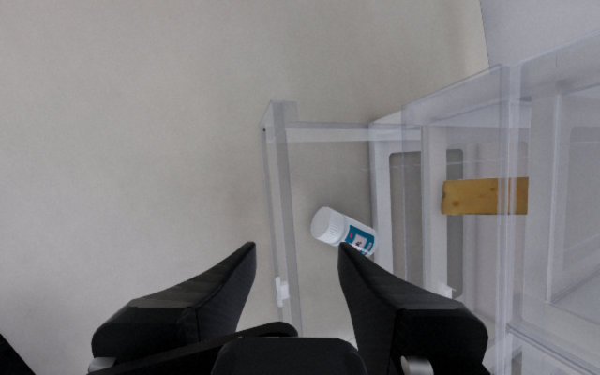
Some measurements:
Q: I'd like the distance from the camera to the point at [112, 78]. (Unit: cm) Digits only.
A: 15.5
Q: What's the depth of the point at [118, 242] in this frame, in cm? Digits only.
A: 16.3
Q: Depth to the point at [345, 287], please. (Unit: cm) Digits only.
A: 10.1
Q: Distance from camera: which is greater, the point at [38, 194] or the point at [487, 57]?
A: point at [487, 57]
